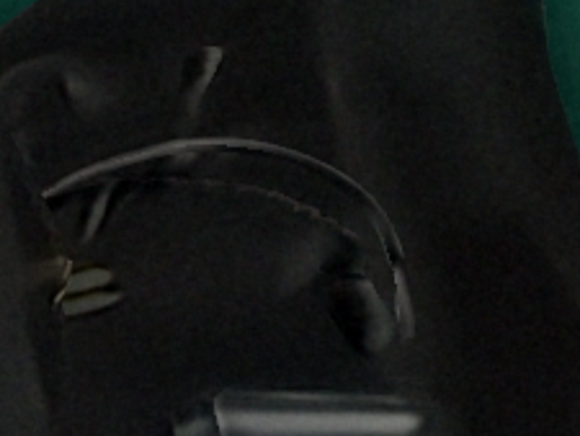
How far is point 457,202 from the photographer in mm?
195

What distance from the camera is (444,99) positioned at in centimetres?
20.3

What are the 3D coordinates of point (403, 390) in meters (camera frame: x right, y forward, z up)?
(0.020, 0.190, -0.031)

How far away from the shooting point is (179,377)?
205mm

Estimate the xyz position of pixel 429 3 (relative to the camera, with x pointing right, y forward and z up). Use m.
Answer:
(0.027, 0.207, 0.042)

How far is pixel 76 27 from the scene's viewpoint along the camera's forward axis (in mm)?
220

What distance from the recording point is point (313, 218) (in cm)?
19.9

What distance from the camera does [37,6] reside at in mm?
224

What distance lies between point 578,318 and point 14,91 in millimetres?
123

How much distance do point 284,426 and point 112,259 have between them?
0.050m

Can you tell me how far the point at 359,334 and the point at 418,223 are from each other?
0.076 ft

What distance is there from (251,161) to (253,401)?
4.8 centimetres

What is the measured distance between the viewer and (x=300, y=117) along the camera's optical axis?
0.207 m

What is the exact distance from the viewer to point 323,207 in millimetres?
202

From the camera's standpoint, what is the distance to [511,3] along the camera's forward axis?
20.7cm

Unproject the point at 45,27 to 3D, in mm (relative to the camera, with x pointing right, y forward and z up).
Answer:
(-54, 221, 42)
